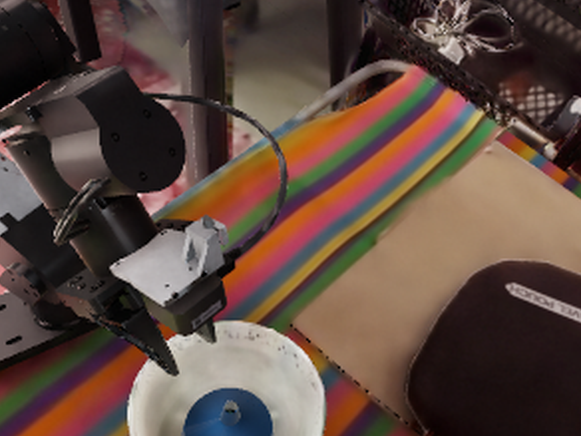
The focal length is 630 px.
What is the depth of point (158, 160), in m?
0.38
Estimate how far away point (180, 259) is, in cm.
42.6
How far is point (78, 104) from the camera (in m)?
0.35
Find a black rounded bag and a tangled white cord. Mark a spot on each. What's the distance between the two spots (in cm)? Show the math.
Black rounded bag: at (550, 399), depth ≈ 65.8 cm
Tangled white cord: at (448, 46), depth ≈ 104.7 cm
Offset across the image ≈ 52.2 cm
Depth offset = 104.7 − 65.8 = 38.9 cm
Straight-line distance = √(offset across the image² + depth offset²) = √(52.2² + 38.9²) = 65.1 cm
